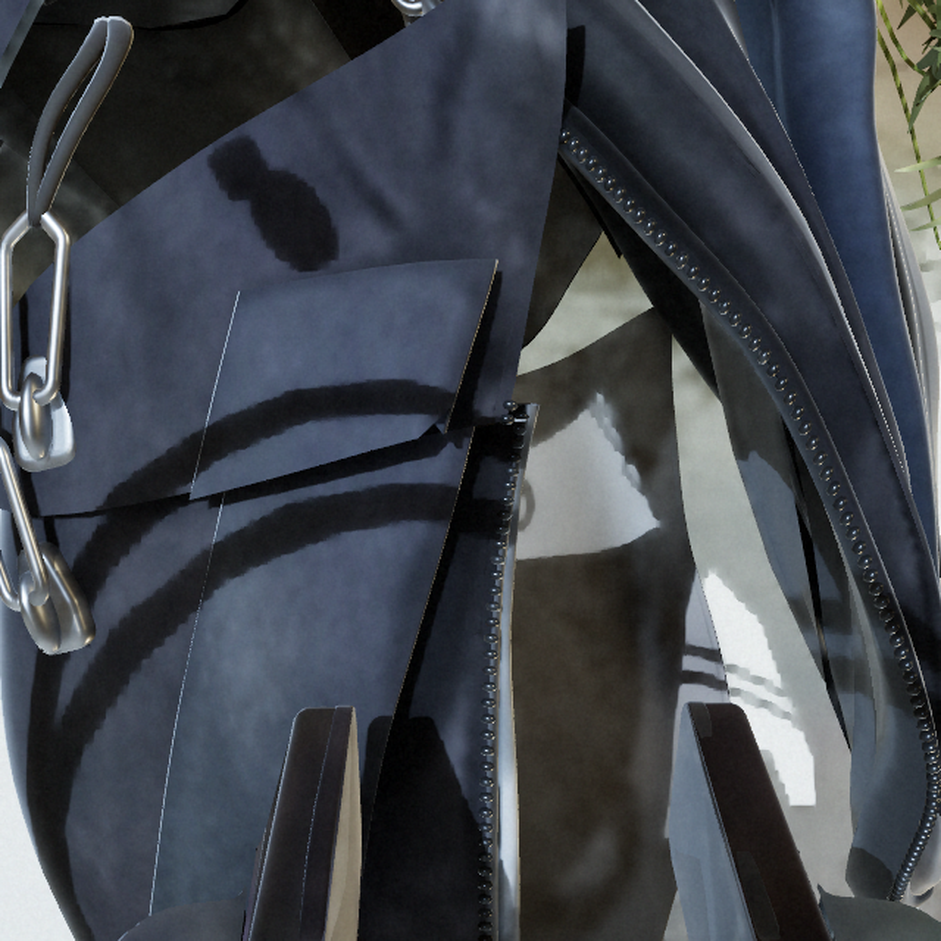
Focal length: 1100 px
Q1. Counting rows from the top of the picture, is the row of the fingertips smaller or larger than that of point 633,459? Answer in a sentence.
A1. The row number is larger for the fingertips.

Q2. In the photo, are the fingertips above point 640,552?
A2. No.

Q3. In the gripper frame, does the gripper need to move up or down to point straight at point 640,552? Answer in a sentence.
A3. In the gripper frame, pointing straight at point 640,552 requires the gripper to move down.

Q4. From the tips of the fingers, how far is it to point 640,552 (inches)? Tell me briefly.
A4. Straight-line range from the fingertips to point 640,552: 12.7 in.

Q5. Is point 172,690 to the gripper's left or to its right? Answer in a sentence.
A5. Point 172,690 is positioned to the gripper's left.

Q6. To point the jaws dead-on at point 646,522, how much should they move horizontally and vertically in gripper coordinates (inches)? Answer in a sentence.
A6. To center point 646,522 on the tool axis, the gripper moves 2.6 in to the right and 4.5 in down.

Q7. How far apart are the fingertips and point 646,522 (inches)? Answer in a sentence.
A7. Right now, point 646,522 is 12.8 in from the gripper tips.

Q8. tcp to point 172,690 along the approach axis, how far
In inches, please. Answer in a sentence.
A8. Along the tool axis, point 172,690 sits beyond the tool tip by 0.9 in.

